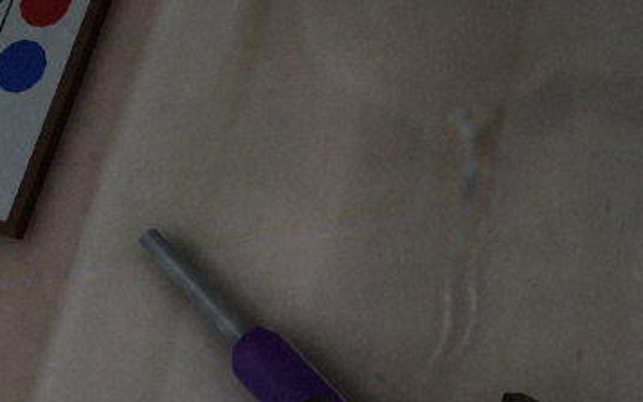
<question>Depth order question: does point x=107, y=100 come after point x=499, y=118 going away from the camera?</question>
<answer>Yes</answer>
<question>Depth order question: does point x=566, y=287 come after point x=238, y=193 going away from the camera?</question>
<answer>No</answer>
<question>Depth order question: does point x=96, y=103 come after point x=395, y=157 going away from the camera?</question>
<answer>Yes</answer>
<question>How much is the distance from point x=238, y=193 to point x=107, y=100 (centimetres)?</question>
<answer>6.7</answer>
<question>distance from camera to point x=168, y=103 (centimetres)?</question>
<answer>20.6</answer>
<question>Between point x=395, y=157 and point x=566, y=287, what's the distance (centimetres)?</question>
<answer>7.0</answer>
